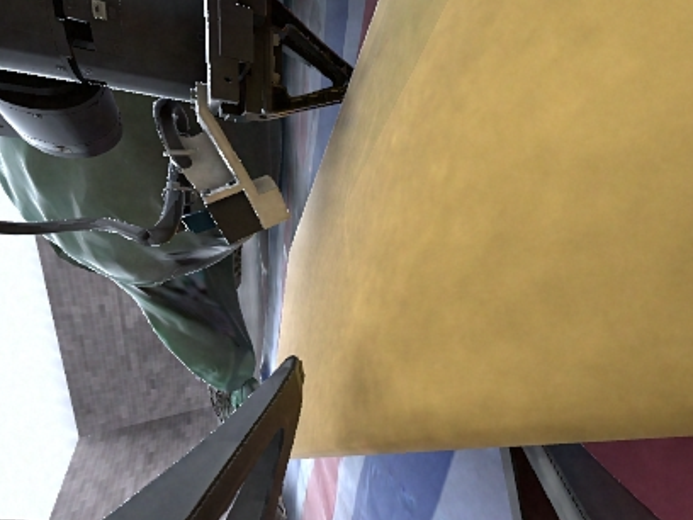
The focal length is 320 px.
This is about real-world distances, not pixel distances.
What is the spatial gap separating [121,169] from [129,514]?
1.247ft

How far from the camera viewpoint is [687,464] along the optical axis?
7.3 cm

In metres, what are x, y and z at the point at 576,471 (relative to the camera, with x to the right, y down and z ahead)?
(0.045, 0.040, 0.055)

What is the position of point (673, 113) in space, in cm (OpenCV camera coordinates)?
(3.5, -1.6, 2.7)

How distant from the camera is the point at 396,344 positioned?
8.2 cm

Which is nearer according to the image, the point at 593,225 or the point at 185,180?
the point at 593,225

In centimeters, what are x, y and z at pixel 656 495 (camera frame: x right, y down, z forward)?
(9.2, 6.9, 8.0)

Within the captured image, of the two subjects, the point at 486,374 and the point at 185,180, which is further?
the point at 185,180

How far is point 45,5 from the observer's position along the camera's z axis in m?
0.15

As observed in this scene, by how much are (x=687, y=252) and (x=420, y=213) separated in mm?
58

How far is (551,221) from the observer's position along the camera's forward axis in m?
0.04

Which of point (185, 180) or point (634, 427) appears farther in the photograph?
point (185, 180)

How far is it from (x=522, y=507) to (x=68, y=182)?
0.47 m

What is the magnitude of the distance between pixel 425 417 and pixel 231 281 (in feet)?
2.75

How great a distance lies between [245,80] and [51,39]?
0.08 meters

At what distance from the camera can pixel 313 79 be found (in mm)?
365

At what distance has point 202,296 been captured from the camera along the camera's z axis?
70.1cm

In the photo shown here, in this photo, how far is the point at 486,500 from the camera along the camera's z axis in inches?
5.72

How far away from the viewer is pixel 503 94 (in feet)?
0.18

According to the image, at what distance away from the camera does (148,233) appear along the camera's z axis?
0.19m
